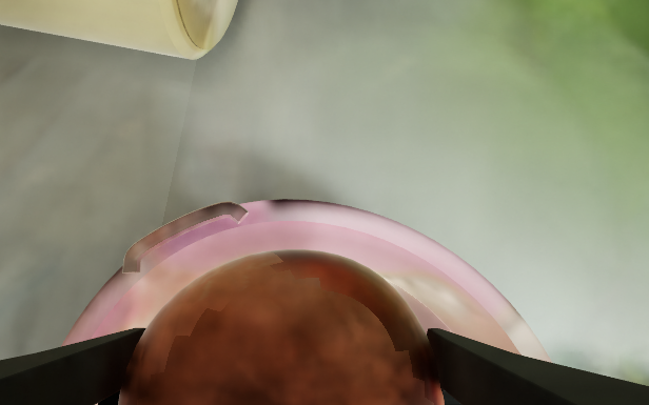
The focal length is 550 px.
farther from viewpoint point [538, 65] vs point [224, 274]:
Point [538, 65].
camera-to-point [332, 162] distance:
25.6 cm.
point [385, 203] depth estimate:
25.2 cm.
point [313, 169] depth estimate:
25.6 cm.
